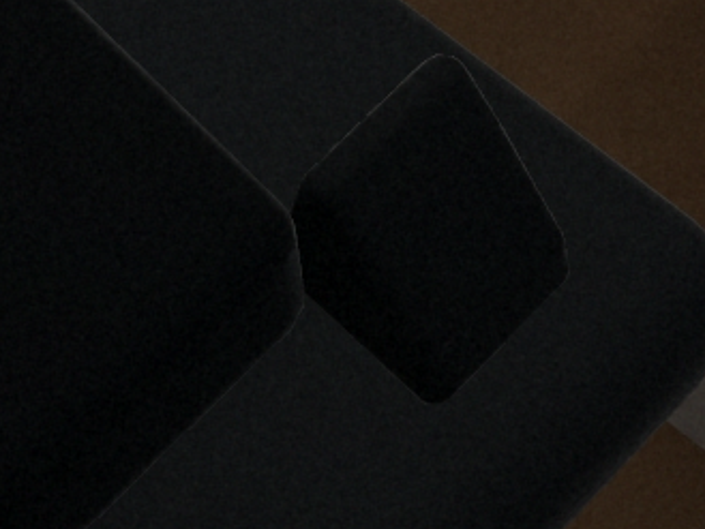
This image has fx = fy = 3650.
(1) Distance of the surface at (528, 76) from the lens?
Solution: 1680 mm
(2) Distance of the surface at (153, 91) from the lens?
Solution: 745 mm
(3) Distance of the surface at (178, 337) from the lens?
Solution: 727 mm
